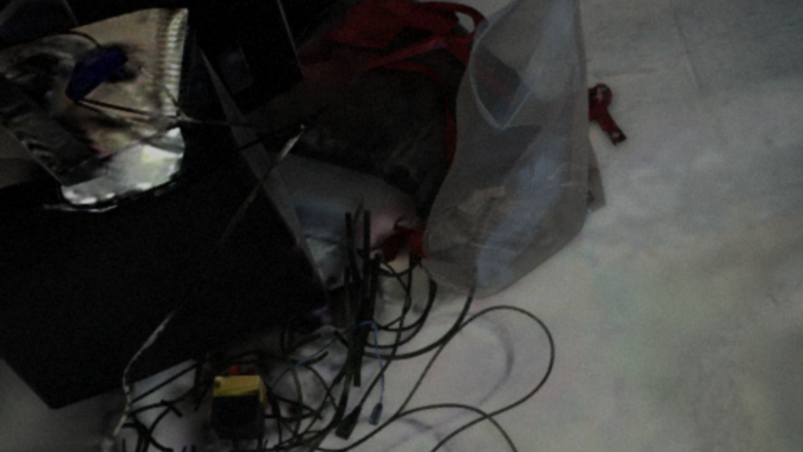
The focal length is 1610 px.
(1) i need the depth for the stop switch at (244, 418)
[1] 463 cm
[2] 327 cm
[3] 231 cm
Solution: [3]
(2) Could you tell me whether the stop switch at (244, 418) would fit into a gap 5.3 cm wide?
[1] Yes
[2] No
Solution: [2]
